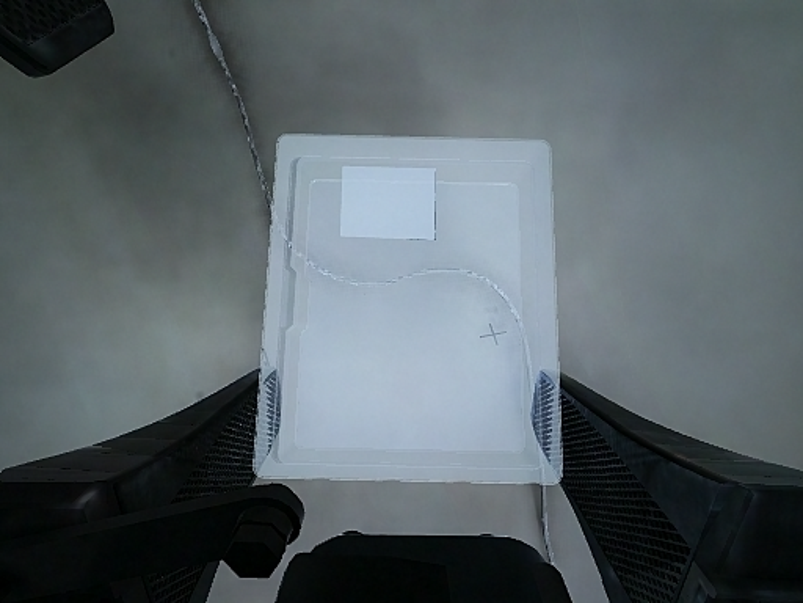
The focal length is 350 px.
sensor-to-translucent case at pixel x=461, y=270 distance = 4.4 inches
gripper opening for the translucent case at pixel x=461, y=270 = 3.5 inches
